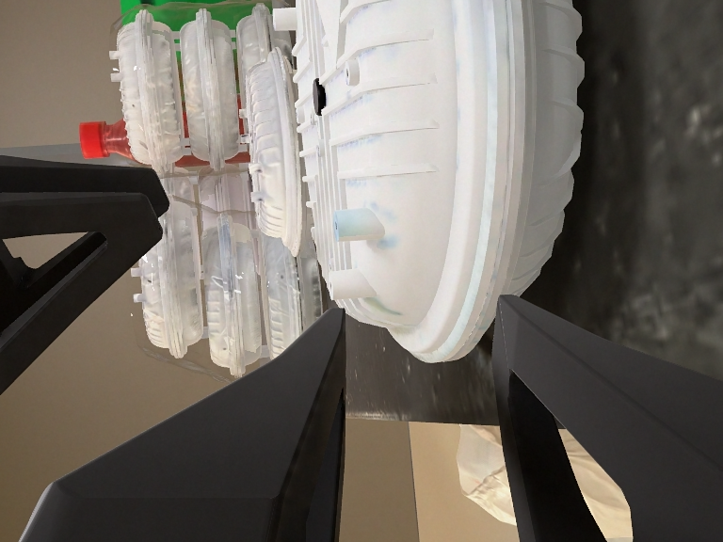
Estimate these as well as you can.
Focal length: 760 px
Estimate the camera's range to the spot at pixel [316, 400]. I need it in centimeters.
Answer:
I'd say 8.0 cm.
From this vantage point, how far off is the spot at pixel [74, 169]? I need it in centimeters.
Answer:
Roughly 24.2 cm from the viewpoint.
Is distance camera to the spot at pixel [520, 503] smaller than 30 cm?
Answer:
yep
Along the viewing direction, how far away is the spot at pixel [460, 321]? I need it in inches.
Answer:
Close to 7.7 in.
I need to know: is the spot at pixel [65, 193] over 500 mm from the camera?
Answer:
nope
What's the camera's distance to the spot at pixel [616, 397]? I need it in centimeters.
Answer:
Maybe 7.5 cm.
